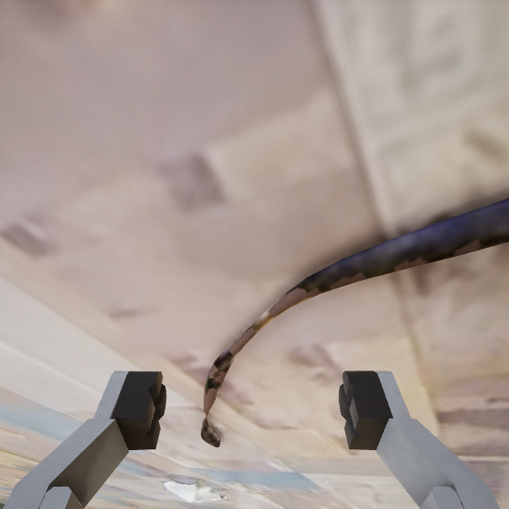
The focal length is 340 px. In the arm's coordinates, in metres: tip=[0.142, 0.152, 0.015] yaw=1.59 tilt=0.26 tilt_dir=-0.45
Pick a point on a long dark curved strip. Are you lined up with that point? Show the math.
Long dark curved strip: pixel (480, 223)
Where the gripper would land: (265, 277)
Gap right in the image: about 0.064 m
Gap up in the image: about 0.046 m
Image right, in the arm's axes = (cos(yaw), sin(yaw)) = (cos(1.59), sin(1.59)) = (-0.019, 1.000)
Image up, in the arm's axes = (-sin(yaw), cos(yaw)) = (-1.000, -0.019)
Move = gap right * image right + gap up * image up = 0.064 * (-0.019, 1.000) + 0.046 * (-1.000, -0.019) = (-0.047, 0.063) m
Goal = tip + move = (0.142, 0.152) + (-0.047, 0.063) = (0.095, 0.215) m
Length of the move = sqrt((-0.047)^2 + 0.063^2) = 0.079 m
Lined up (within 0.02 m)? 0.079 >= 0.02, so no
